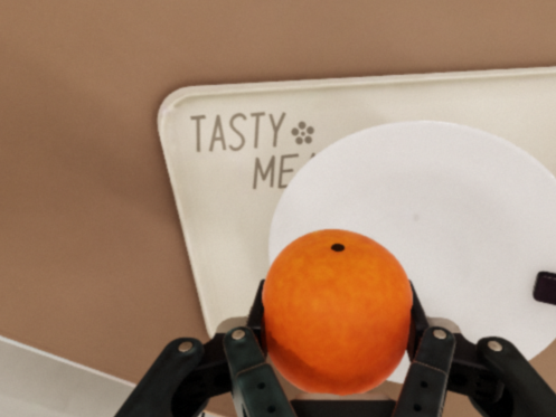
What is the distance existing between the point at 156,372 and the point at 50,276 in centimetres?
28.6

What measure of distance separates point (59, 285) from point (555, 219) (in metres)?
0.417

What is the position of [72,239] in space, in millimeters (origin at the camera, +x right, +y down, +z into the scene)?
(-182, 28, 337)

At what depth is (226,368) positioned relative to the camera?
13.1cm

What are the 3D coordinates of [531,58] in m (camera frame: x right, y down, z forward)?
(0.222, -0.131, 0.271)

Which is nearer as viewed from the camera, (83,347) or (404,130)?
(404,130)

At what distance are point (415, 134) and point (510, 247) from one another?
0.350 ft

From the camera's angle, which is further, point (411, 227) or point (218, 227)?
point (218, 227)

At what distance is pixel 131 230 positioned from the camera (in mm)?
334

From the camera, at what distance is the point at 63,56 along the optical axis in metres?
0.276

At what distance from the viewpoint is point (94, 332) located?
1.247ft

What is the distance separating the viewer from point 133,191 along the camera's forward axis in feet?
1.046

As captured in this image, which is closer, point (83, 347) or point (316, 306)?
point (316, 306)

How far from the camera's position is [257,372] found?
0.112 metres

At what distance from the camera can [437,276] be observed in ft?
0.848

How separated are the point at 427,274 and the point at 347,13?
215 mm

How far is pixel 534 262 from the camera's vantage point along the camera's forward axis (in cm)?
21.2

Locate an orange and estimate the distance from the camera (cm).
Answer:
[361,310], 12.9 cm
